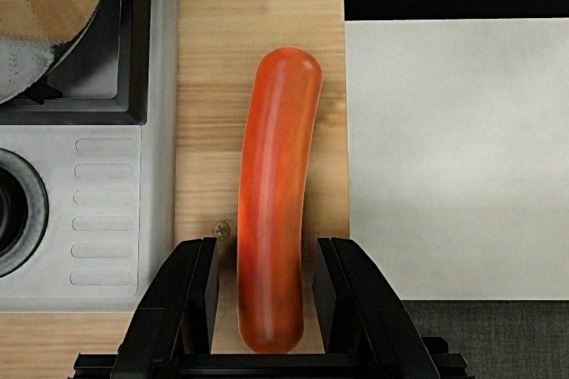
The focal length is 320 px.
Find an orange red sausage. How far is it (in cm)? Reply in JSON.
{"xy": [271, 220], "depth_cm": 10.6}
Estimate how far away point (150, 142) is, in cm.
12.0
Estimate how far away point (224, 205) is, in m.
0.13
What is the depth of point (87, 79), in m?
0.12
